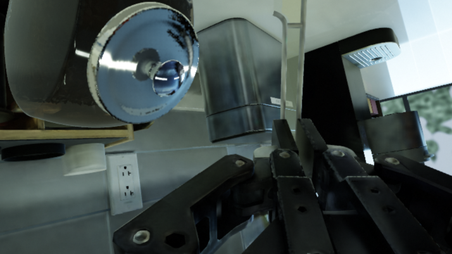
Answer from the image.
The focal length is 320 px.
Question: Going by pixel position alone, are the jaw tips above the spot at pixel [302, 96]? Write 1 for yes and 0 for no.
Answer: 0

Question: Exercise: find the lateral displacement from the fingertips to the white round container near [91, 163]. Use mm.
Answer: 242 mm to the left

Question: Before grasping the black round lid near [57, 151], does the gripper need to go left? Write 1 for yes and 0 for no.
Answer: 1

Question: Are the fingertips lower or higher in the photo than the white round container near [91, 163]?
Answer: higher

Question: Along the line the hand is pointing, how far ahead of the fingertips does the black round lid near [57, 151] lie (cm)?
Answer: approx. 22.6 cm

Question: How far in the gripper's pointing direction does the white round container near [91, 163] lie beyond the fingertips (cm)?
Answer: approx. 26.5 cm

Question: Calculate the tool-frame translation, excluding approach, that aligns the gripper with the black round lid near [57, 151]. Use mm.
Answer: 266 mm to the left and 131 mm down

